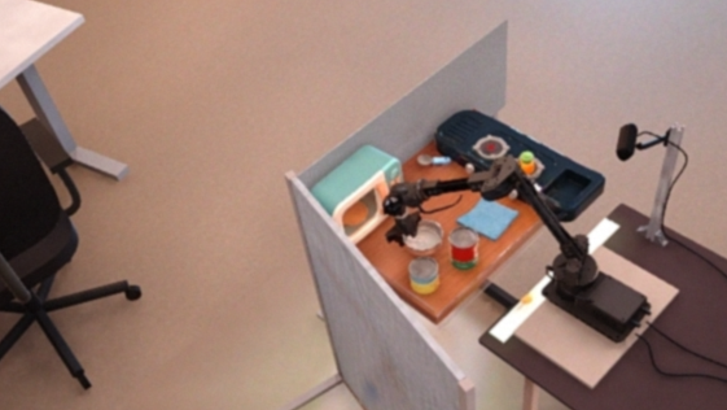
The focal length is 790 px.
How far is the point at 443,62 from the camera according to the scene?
11.577ft

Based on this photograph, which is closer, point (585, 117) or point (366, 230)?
point (366, 230)

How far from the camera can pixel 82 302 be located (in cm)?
272.0

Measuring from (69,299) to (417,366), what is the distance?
1559mm

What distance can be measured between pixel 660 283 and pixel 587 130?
1488 mm

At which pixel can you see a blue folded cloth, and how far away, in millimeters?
(496, 221), 1907 millimeters

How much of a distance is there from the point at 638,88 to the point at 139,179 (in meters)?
2.08

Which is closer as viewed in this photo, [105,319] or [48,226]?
[48,226]

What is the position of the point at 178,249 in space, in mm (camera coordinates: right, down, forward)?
(-696, 168, 2954)

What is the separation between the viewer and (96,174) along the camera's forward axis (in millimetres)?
3297

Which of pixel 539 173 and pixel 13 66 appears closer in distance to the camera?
pixel 539 173

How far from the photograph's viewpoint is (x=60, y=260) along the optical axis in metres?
2.37

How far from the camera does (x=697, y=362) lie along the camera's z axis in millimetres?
1606

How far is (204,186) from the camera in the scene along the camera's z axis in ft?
10.41

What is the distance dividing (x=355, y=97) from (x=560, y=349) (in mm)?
1993

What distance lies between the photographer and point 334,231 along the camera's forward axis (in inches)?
66.80

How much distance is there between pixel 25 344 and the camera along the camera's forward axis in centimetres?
273.5

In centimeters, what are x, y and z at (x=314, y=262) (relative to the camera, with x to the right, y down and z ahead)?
(-12.7, 14.9, 202.8)
